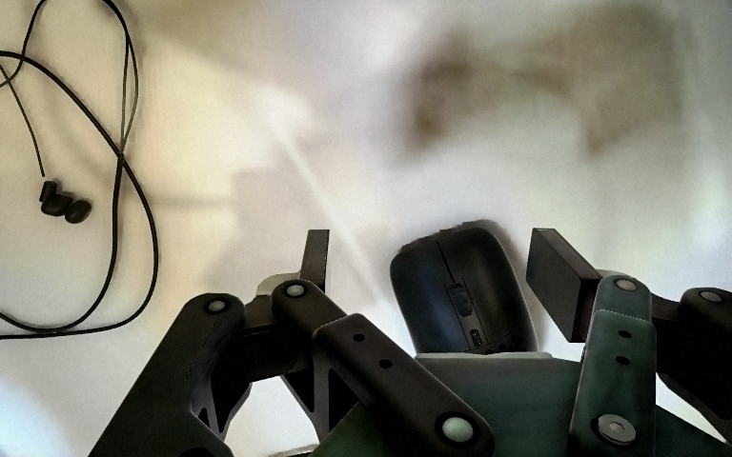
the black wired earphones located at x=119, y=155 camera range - 210 millimeters
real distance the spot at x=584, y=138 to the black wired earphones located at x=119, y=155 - 218 millimeters
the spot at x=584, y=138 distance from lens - 225 millimeters
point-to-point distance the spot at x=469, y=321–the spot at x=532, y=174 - 79 millimeters
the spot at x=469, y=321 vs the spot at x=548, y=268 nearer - the spot at x=548, y=268
